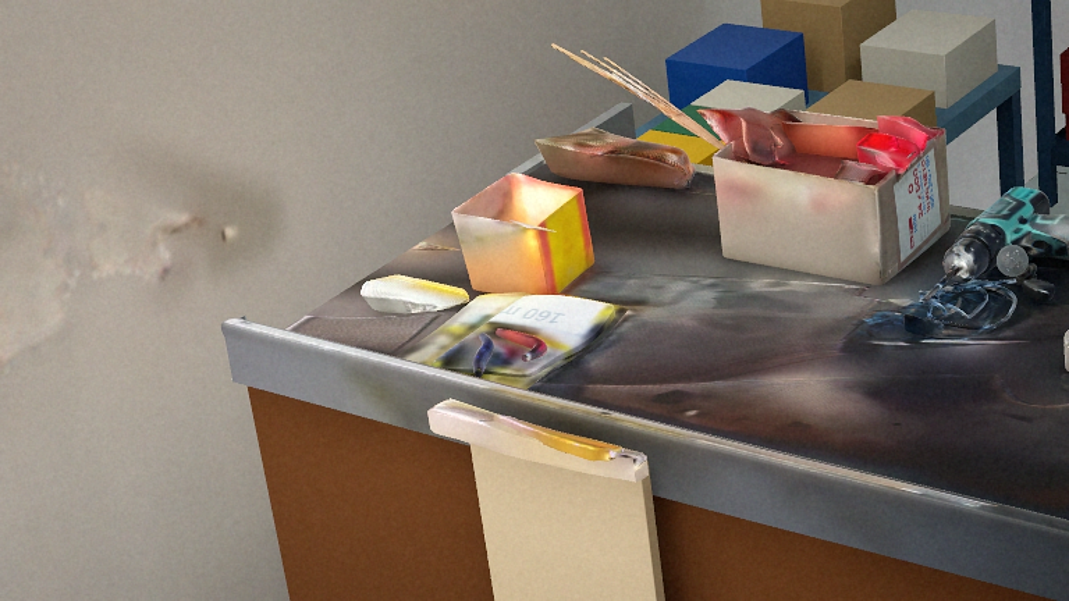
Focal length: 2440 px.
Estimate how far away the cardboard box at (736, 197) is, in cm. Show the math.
Physical span ≈ 17.2 cm
Edge pixels: (724, 257), (756, 108)
Apparent span = √((756 − 724)² + (257 − 108)²) = 152 px
Depth = focal length × physical span / apparent span = 2440 × 17.2 / 152 = 276.1 cm
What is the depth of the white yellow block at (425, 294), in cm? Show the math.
Physical span ≈ 11.3 cm
Edge pixels: (361, 294), (467, 294)
Apparent span = 467 − 361 = 106 px
Depth = focal length × physical span / apparent span = 2440 × 11.3 / 106 = 260.1 cm
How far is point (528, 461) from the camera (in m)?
2.323
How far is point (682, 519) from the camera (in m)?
2.278
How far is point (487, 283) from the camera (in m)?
2.634
